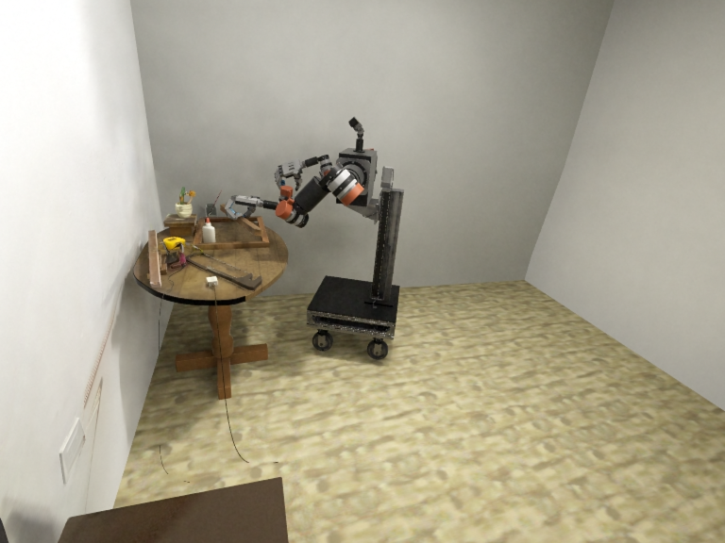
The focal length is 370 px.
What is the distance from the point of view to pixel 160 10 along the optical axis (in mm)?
2151

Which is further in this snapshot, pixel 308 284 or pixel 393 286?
pixel 308 284

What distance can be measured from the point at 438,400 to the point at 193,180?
218.1 centimetres

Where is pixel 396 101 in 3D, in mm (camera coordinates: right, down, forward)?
(255, -1260, 2752)

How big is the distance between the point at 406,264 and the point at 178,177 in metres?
1.990

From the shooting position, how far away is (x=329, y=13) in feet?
7.873

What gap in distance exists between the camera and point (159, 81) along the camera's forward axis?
7.508 feet

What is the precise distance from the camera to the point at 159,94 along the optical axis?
2.316 m

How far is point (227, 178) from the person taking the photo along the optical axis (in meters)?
2.649

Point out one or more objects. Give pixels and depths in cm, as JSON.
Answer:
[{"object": "white wall outlet", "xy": [73, 441], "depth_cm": 117.8}, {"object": "wooden stand", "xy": [177, 229], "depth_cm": 216.2}, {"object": "hacksaw", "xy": [245, 280], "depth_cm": 169.4}, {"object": "long wooden strip", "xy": [152, 248], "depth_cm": 181.1}]

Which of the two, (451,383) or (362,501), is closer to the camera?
(362,501)

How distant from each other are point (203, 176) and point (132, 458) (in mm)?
1765

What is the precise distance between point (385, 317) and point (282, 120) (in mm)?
1530

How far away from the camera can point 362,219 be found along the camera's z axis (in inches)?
122.48

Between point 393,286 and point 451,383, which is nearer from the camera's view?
point 451,383

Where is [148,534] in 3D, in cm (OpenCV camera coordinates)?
(-58.2, 71.8, 101.3)

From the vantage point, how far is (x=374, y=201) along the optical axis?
226.8 cm

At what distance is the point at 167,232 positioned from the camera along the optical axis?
7.281ft
